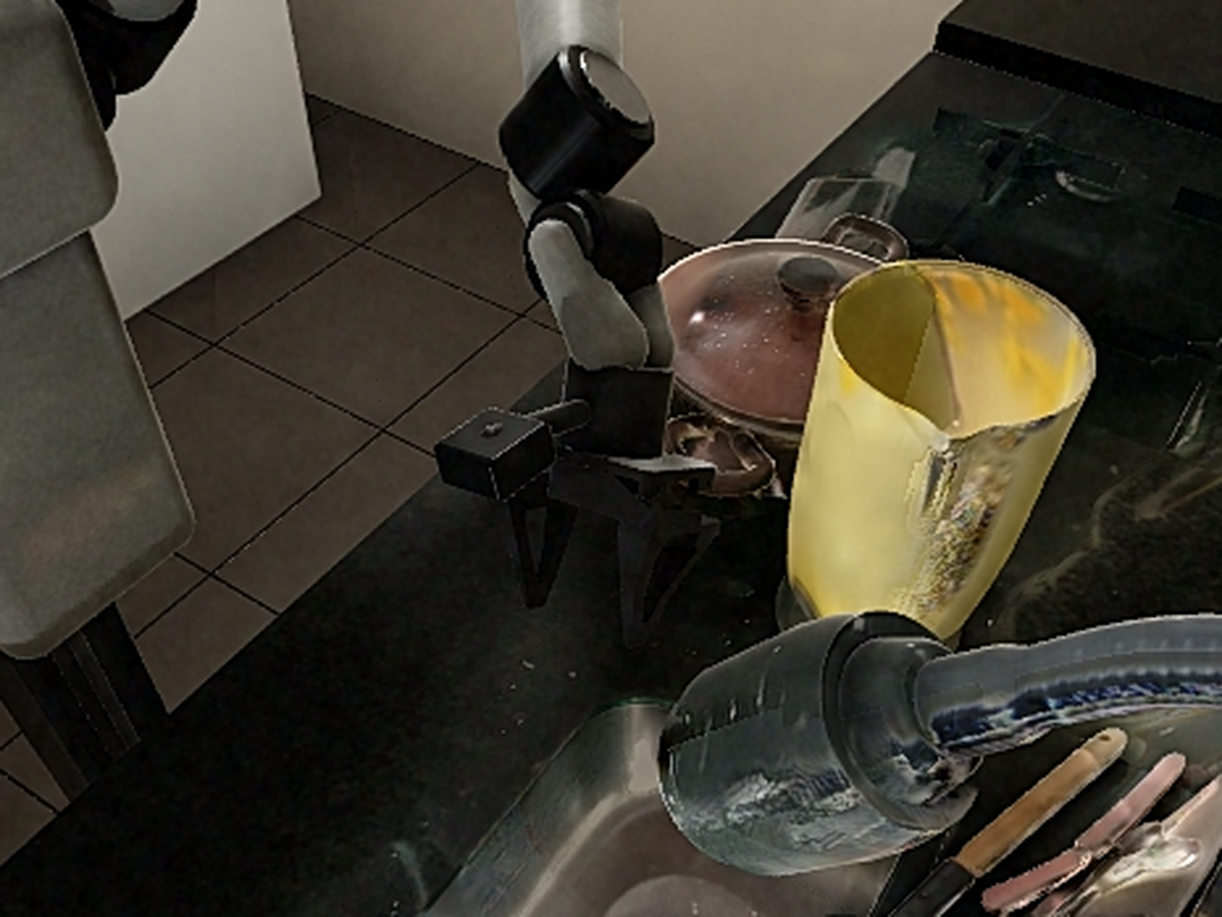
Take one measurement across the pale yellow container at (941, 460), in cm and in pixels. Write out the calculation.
True span ≈ 12.5 cm
Endpoints: (804, 432), (1042, 482)
Span in pixels = √((1042 - 804)² + (482 - 432)²) = 243 px
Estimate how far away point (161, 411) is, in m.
2.166
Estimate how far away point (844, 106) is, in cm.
218.1
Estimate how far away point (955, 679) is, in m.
0.188
